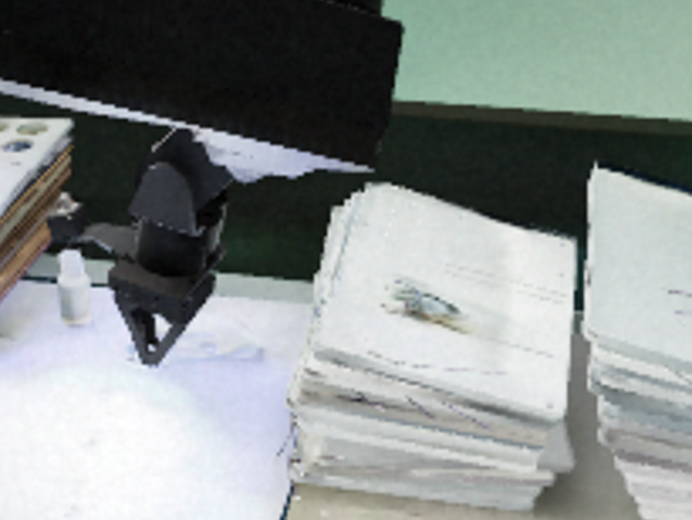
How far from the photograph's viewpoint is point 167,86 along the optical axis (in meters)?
0.86

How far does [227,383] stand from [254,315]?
11.4cm

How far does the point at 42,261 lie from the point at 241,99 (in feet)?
2.35

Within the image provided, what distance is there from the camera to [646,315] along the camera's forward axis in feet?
3.88

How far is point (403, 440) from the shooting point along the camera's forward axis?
1217 mm

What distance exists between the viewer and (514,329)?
1264 mm

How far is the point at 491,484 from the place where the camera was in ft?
3.98

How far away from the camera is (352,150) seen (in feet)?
3.10

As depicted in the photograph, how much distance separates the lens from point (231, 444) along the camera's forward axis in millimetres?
1285

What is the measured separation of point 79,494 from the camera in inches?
48.26

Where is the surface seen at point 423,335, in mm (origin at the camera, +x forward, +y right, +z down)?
(1227, 58, 57)

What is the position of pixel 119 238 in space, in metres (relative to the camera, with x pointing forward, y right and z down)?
(1.289, -0.181, -0.018)

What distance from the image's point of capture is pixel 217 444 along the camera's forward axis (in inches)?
50.58

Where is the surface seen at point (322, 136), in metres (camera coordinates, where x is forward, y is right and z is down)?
(0.929, -0.014, -0.070)

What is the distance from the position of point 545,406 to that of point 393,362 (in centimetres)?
11.2
